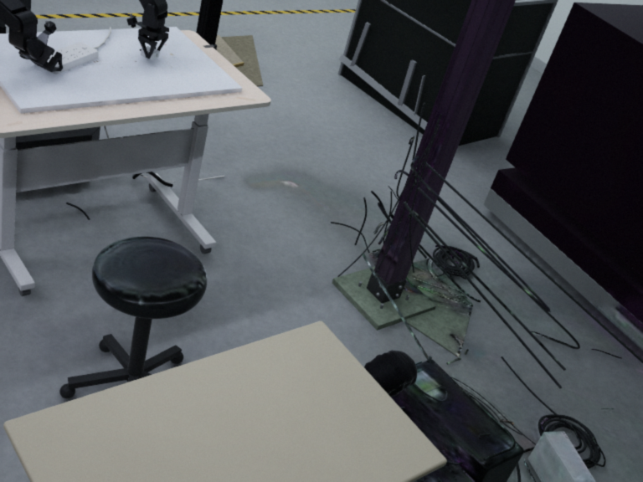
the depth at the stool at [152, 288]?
That's 2.2 metres.
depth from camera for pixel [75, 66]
Around 2.7 metres.
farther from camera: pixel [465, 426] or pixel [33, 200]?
That's pixel [33, 200].
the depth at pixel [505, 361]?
Depth: 3.2 metres.
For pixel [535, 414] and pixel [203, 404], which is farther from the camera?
Pixel [535, 414] is further away.
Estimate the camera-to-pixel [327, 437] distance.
Depth: 1.8 metres.
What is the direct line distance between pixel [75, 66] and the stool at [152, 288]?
The distance is about 0.9 metres.
